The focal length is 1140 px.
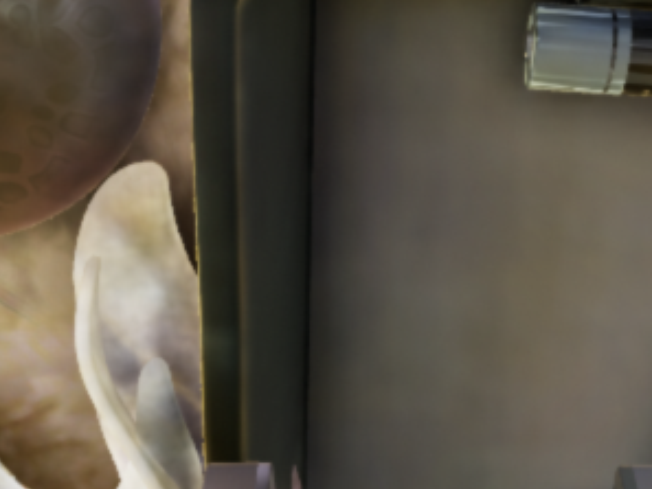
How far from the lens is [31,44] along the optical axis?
0.641 ft

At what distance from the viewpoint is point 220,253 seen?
0.166m

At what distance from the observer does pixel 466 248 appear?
214mm

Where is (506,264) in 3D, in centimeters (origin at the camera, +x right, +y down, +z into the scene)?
(3.4, 0.4, 21.5)

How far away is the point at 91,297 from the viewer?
0.683 ft

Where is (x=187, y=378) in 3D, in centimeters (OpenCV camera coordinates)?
(-2.6, 2.6, 22.0)

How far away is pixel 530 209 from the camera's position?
209 millimetres

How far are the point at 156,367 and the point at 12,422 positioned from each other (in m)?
0.063

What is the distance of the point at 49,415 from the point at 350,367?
0.222ft

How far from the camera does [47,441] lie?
0.824ft

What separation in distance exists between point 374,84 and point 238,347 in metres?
0.055

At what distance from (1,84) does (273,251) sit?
0.055m

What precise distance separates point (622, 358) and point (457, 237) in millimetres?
43

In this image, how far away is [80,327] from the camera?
20.7 cm

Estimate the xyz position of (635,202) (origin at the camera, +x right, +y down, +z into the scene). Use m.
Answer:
(0.057, -0.008, 0.207)

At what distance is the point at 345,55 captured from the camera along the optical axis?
0.651ft

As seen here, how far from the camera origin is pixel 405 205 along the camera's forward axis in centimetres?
21.1
